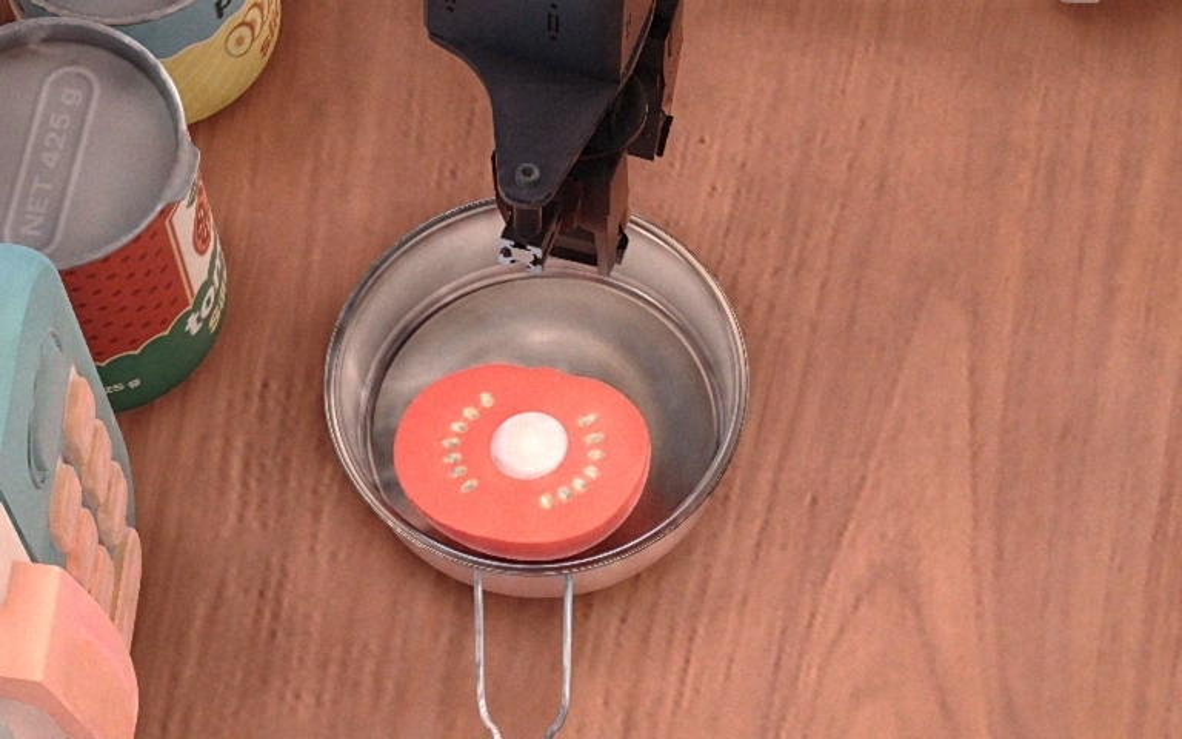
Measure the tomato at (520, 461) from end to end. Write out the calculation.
Real size ≈ 6.1 cm
Edges: (395, 436), (644, 486)
Size in the image = √((644 − 395)² + (486 − 436)²) = 254 px
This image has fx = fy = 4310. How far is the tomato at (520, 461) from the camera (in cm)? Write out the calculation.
Distance = focal length × real size / size in the image = 4310 × 6.1 / 254 = 103.5 cm
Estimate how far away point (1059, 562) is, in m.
1.016
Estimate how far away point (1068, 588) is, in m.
1.013
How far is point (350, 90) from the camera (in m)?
1.079
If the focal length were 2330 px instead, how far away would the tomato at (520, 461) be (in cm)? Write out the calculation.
Distance = focal length × real size / size in the image = 2330 × 6.1 / 254 = 56.0 cm
